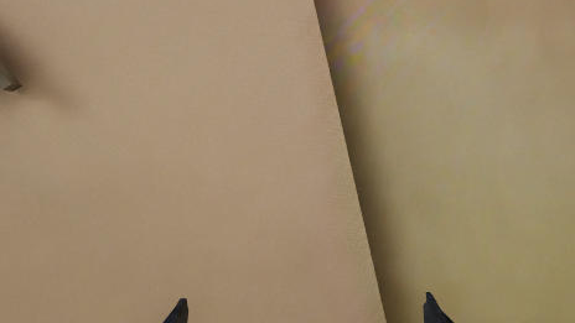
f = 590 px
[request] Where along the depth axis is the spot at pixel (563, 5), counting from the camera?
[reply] about 241 millimetres
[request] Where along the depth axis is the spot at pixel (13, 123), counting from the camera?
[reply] about 219 millimetres
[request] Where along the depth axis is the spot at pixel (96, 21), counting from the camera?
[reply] about 218 millimetres
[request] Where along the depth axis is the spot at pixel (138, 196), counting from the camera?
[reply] about 222 millimetres
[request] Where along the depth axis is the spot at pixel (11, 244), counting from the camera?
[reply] about 222 millimetres
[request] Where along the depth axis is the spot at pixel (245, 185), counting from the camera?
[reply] about 223 millimetres
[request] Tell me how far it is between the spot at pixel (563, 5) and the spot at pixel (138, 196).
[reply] about 187 millimetres
